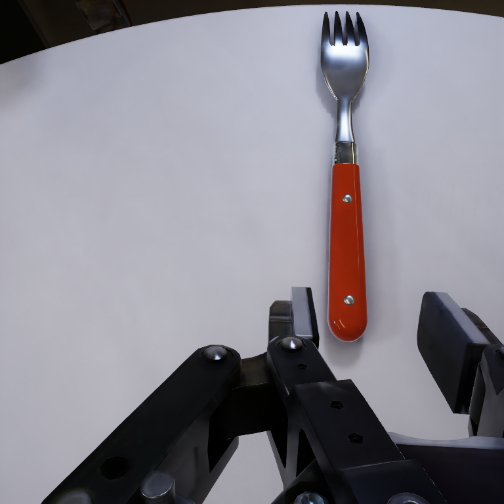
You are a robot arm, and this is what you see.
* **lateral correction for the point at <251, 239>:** Left: 4.1 centimeters.
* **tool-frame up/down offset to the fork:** Up: 2.0 centimeters.
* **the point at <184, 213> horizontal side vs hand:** Left.
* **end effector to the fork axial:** 7.9 centimeters.
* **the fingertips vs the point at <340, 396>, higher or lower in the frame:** Higher.
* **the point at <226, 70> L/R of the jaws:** Left.
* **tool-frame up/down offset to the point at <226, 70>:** Up: 8.0 centimeters.
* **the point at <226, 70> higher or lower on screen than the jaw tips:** Higher.
